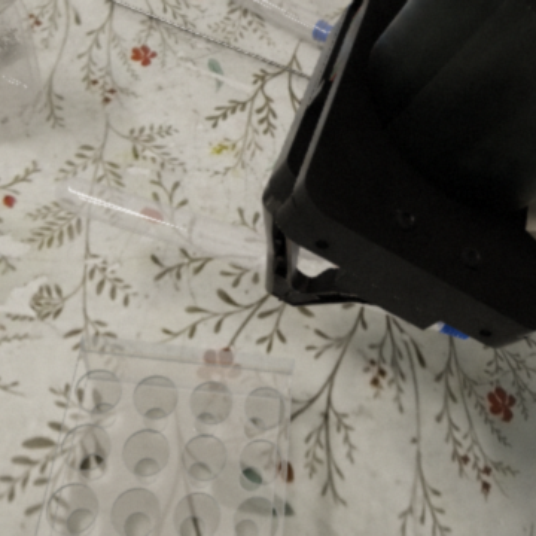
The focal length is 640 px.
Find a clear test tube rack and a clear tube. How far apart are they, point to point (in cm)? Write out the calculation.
Clear test tube rack: at (124, 371), depth: about 22.2 cm
Clear tube: at (115, 212), depth: about 23.1 cm
Difference across the image: about 5.6 cm
Depth difference = 23.1 - 22.2 = 0.9 cm
Total distance = sqrt(difference across the image^2 + depth difference^2) = sqrt(5.6^2 + 0.9^2) = 5.7 cm
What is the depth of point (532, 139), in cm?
12.9
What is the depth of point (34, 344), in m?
0.254
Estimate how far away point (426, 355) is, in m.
0.293
